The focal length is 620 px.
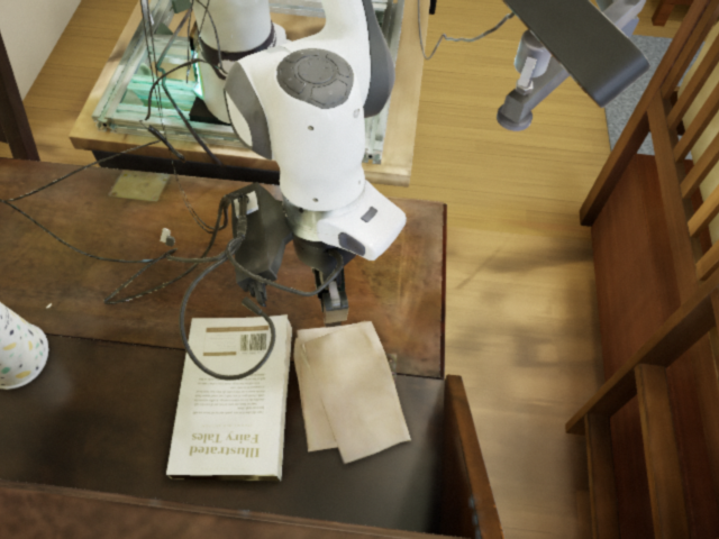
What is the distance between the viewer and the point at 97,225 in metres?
0.938

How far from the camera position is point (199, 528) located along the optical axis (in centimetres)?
44.8

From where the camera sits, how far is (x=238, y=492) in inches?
27.81

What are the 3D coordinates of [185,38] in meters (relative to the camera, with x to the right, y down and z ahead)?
(-0.331, -0.440, 1.176)

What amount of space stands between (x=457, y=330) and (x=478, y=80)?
1059 millimetres

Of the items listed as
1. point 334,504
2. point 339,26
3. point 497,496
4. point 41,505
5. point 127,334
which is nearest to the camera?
point 41,505

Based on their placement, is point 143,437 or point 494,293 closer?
point 143,437

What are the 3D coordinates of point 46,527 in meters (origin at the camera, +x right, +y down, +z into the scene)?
(-0.226, 0.186, 0.445)

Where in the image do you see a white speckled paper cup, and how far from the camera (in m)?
(15, 347), 0.729 m

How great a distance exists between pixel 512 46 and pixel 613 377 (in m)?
1.557

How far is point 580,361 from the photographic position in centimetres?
170.5

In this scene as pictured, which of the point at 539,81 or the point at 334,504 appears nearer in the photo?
the point at 539,81

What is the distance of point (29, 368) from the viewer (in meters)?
0.761

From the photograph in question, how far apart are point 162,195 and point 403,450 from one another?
1.823 feet

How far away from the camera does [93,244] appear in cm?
91.3

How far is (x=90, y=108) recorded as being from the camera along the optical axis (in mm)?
1124

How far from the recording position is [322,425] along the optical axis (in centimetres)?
75.0

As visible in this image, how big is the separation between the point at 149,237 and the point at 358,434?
0.438 m
